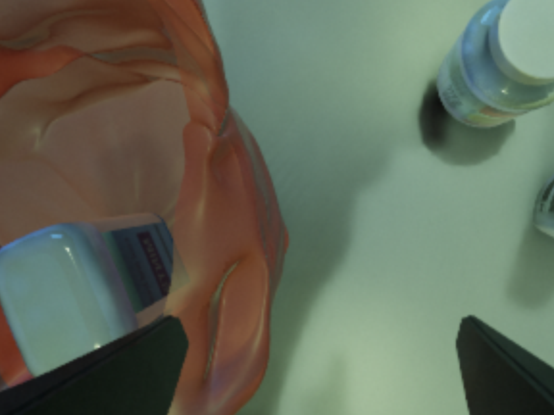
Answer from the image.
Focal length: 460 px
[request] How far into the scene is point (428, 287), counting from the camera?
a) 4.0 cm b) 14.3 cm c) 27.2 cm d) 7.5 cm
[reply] c)
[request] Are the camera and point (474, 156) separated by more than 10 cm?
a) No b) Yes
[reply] b)
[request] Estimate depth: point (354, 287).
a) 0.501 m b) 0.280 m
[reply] b)
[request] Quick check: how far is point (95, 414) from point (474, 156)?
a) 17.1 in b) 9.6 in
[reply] b)
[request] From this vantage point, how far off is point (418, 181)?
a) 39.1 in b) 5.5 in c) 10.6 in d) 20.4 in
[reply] c)
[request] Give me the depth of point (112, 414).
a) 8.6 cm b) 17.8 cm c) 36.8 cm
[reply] a)
